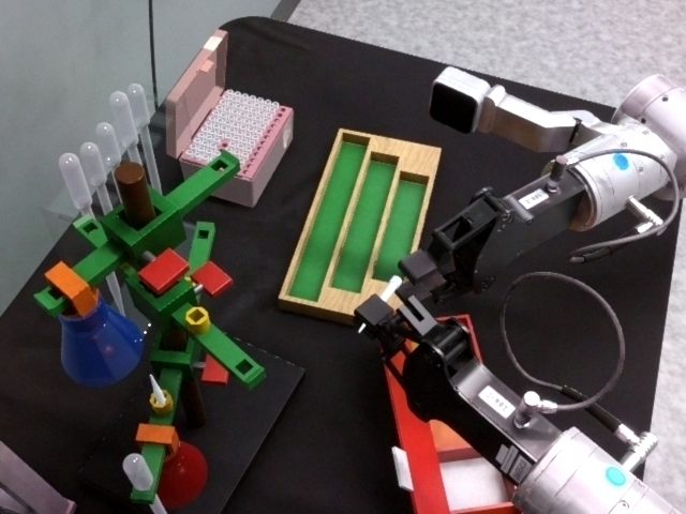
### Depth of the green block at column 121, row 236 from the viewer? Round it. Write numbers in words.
Forty-four centimetres

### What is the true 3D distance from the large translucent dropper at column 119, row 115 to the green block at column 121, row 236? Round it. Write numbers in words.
Nineteen centimetres

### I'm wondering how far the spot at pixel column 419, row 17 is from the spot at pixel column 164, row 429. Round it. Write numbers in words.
One hundred ninety-two centimetres

